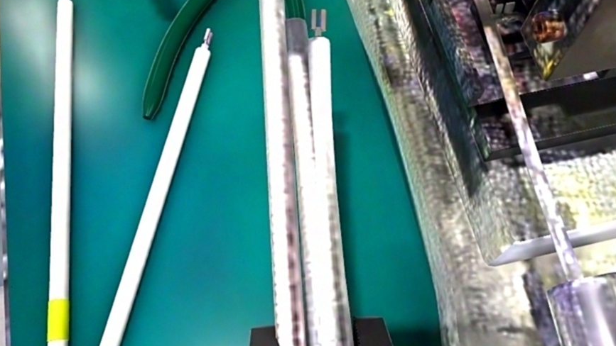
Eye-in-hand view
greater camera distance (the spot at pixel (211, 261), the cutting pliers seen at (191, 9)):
cutting pliers seen at (191, 9)
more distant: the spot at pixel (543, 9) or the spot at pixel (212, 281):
spot at pixel (212, 281)
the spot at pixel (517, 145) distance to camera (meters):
0.208
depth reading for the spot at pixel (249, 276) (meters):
0.253
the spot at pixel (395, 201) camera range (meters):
0.268
